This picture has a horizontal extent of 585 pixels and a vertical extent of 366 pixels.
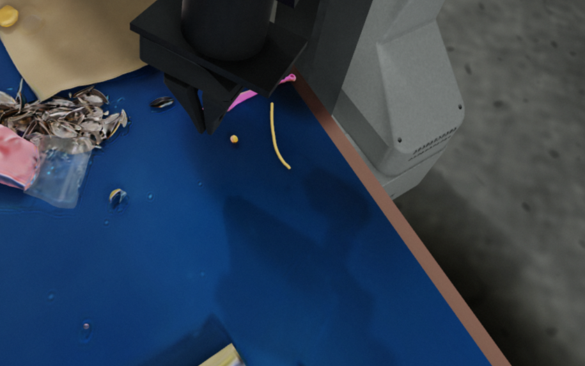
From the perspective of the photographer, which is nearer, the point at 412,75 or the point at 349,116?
the point at 412,75

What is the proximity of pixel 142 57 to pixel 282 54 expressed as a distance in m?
0.095

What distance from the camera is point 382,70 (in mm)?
1084

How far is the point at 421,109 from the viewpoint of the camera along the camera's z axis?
112.7 cm

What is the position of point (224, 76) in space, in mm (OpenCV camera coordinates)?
(-44, -69, 342)

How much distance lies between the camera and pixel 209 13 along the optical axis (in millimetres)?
316

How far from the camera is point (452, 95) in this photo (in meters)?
1.161

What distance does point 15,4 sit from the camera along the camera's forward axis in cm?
52.1

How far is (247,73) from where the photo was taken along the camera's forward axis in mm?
341

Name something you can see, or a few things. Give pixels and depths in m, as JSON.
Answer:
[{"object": "small yellow disc", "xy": [6, 18], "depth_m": 0.503}]

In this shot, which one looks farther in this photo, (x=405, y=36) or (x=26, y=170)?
(x=405, y=36)

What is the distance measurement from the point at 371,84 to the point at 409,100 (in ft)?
0.286

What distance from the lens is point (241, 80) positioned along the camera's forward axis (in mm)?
338

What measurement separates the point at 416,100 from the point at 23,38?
80.6cm

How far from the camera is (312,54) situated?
92.5cm

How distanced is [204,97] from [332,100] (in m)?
0.785

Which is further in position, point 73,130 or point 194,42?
point 73,130

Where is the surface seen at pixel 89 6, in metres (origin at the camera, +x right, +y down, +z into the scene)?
(-0.203, -0.178, 0.533)
